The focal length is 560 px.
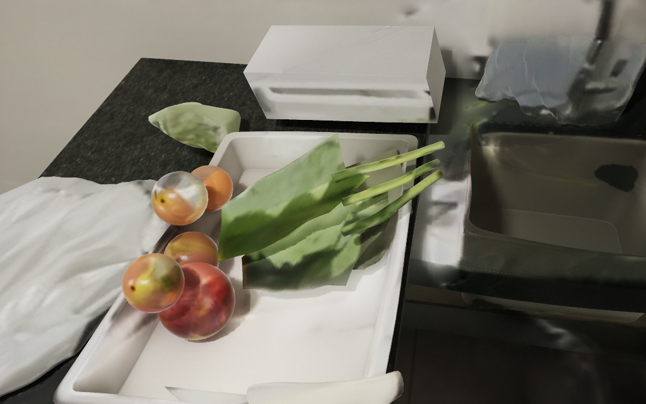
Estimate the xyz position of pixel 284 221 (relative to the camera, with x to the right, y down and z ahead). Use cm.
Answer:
(-5.3, 2.8, 77.8)

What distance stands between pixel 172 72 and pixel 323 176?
620mm

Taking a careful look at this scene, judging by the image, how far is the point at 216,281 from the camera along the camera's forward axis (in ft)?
2.415

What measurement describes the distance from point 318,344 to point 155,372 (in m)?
0.214

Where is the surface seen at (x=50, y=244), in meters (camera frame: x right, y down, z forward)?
(-0.357, 0.056, 0.736)

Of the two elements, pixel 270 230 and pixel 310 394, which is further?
pixel 270 230

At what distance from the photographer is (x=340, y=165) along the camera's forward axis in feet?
2.750

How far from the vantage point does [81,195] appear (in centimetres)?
79.2

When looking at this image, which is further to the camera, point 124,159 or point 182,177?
point 124,159

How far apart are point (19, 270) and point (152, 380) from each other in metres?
0.216

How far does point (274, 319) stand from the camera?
775 millimetres

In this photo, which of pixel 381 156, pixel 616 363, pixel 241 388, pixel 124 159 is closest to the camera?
pixel 241 388

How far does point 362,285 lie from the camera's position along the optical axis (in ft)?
2.654

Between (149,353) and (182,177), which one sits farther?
(182,177)

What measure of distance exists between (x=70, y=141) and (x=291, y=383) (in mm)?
752

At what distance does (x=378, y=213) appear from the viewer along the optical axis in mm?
779

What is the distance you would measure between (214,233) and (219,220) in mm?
28

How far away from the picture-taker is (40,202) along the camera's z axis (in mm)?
763

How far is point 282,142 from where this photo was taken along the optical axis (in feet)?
3.201

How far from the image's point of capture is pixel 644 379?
168.8 centimetres

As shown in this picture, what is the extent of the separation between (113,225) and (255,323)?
0.244 metres

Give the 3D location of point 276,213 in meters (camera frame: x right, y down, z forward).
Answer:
(-0.065, 0.016, 0.792)

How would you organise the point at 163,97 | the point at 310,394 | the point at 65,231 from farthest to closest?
the point at 163,97 → the point at 65,231 → the point at 310,394
